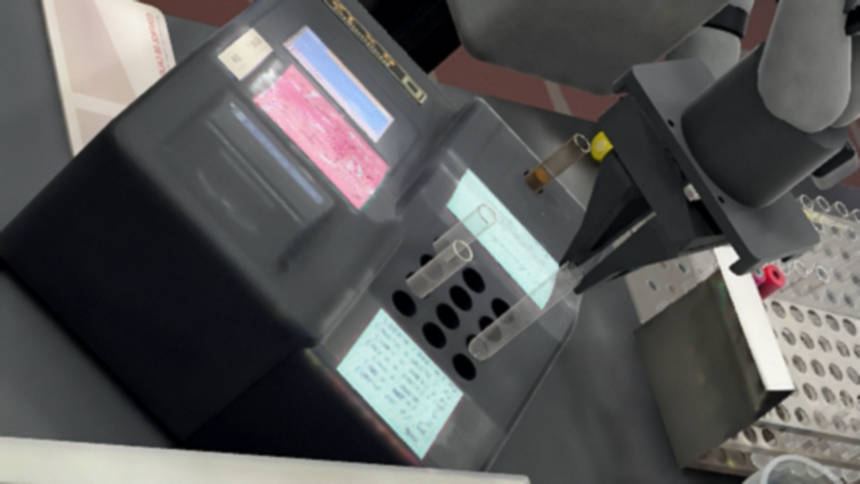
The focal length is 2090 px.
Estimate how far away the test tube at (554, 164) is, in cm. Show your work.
Physical span: about 4.2 cm
Opposite edges: (528, 186), (586, 139)
Span in the image = sqrt((586 - 528)^2 + (186 - 139)^2) = 75 px
Distance from the camera = focal length * physical span / span in the image = 2090 * 4.2 / 75 = 117.0 cm
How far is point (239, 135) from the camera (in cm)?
96.2
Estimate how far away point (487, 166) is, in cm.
113.3
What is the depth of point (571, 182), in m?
1.33
